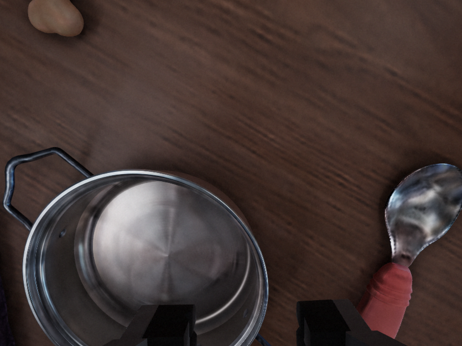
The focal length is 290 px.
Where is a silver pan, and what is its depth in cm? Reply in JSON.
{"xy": [97, 224], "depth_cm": 14.5}
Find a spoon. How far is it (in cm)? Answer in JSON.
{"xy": [422, 219], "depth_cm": 13.9}
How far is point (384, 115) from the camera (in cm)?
13.2
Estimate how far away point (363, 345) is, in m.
0.064
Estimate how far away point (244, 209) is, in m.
0.143
